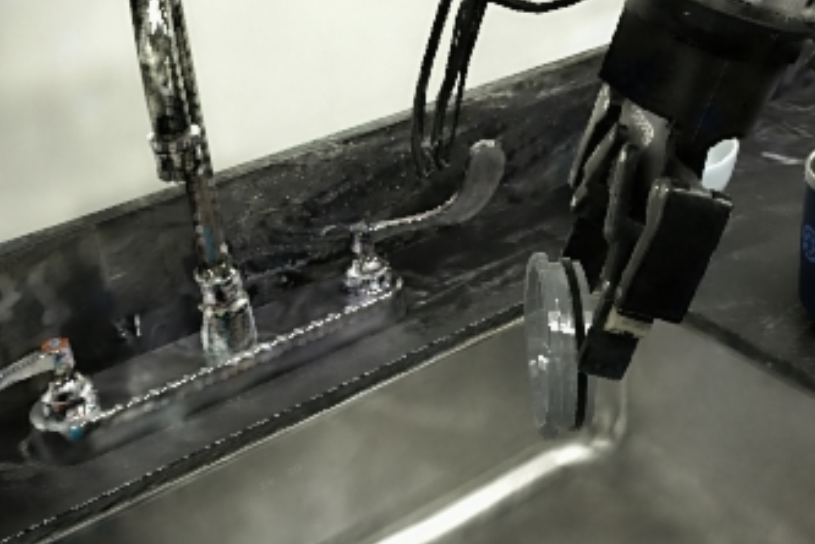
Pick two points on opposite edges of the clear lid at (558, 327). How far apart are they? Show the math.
Physical size ~ 7.6 cm
Edge pixels: (554, 262), (565, 428)
Apparent size = sqrt((565 - 554)**2 + (428 - 262)**2) = 166 px
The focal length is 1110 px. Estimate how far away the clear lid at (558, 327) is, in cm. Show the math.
Distance from the camera = focal length * physical size / apparent size = 1110 * 7.6 / 166 = 50.8 cm
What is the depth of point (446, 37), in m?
0.820
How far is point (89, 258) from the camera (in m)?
0.691
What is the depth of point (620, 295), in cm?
45.4
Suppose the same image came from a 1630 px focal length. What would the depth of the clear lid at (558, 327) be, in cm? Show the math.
Distance from the camera = focal length * physical size / apparent size = 1630 * 7.6 / 166 = 74.6 cm
